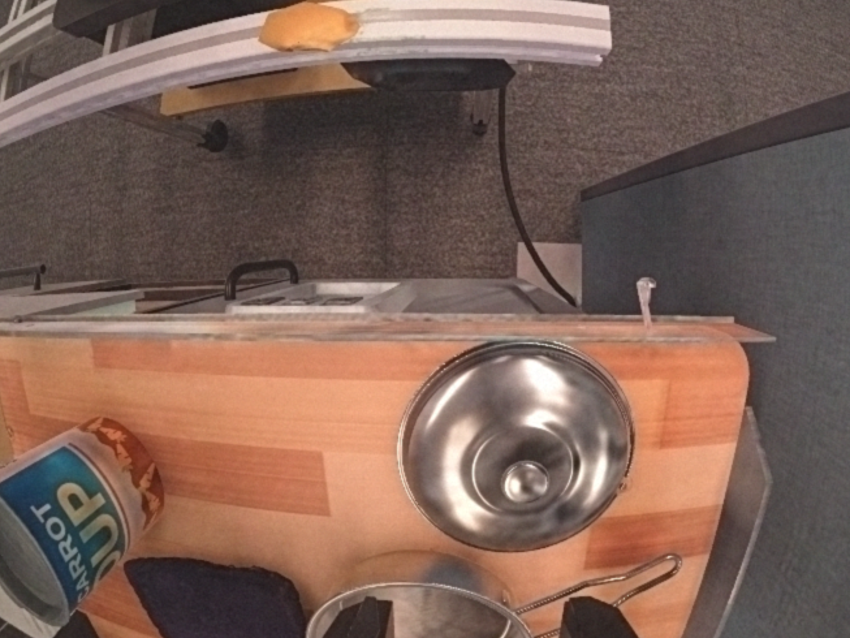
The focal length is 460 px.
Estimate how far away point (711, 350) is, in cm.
16.1
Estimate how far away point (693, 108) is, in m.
0.63
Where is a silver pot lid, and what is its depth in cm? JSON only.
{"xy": [530, 475], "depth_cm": 14.4}
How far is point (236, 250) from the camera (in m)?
0.66
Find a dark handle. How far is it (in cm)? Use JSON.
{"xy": [35, 271], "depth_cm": 47.6}
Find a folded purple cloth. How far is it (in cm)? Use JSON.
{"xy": [202, 606], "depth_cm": 17.0}
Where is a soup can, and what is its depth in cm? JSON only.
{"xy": [112, 496], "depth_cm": 13.3}
